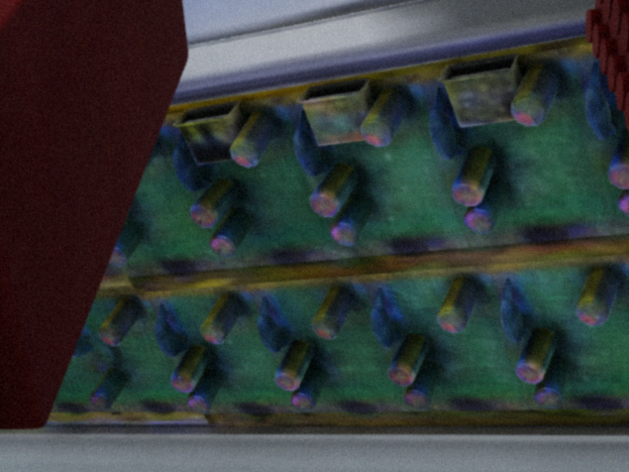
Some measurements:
The depth of the point at (171, 316) is 284 mm.
The distance from the camera to the point at (273, 242) is 255 mm.
In this image, the depth of the point at (149, 402) is roughly 309 mm.
As far as I can tell, the point at (67, 470) is 338 mm from the camera.
Ranking the point at (120, 142) and the point at (513, 59) by depth, the farther comes out as the point at (513, 59).
